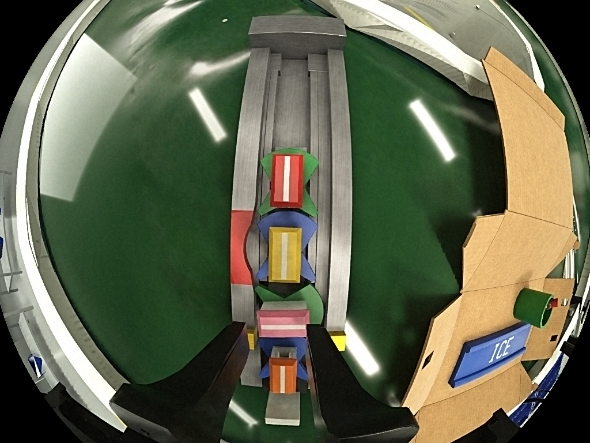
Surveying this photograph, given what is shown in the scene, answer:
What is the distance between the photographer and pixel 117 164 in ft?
0.548

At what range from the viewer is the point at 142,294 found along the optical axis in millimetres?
164

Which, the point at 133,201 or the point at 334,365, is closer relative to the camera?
the point at 334,365

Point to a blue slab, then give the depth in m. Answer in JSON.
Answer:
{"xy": [500, 342], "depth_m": 0.150}

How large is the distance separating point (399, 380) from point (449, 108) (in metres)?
0.304

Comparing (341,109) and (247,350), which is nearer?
(247,350)

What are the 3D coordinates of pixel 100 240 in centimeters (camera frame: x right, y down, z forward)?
(-21.8, 2.2, 16.5)

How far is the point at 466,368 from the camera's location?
15.0 centimetres

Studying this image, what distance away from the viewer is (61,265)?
164 millimetres

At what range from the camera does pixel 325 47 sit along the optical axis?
0.470 ft

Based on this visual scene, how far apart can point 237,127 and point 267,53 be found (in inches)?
2.93

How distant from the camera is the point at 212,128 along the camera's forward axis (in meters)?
0.168

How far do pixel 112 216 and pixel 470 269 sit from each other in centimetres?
35.9

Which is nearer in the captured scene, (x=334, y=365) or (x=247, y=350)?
(x=334, y=365)

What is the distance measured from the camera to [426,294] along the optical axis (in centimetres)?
16.5

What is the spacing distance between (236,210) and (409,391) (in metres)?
0.196

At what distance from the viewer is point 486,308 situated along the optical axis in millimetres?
161

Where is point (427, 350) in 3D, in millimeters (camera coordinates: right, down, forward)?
(100, 97, 116)
